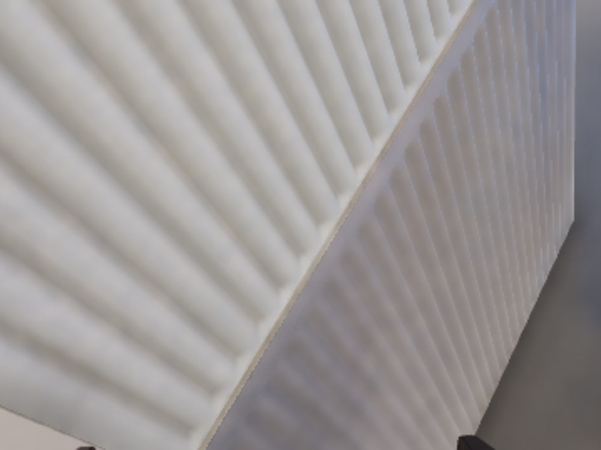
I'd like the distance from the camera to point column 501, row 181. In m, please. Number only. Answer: 0.155
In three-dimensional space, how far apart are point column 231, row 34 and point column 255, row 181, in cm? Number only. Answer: 1.9
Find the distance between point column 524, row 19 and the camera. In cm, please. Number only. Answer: 13.7
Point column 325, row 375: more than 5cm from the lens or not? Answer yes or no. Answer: Yes.
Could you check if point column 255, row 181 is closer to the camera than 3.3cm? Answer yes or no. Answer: No.
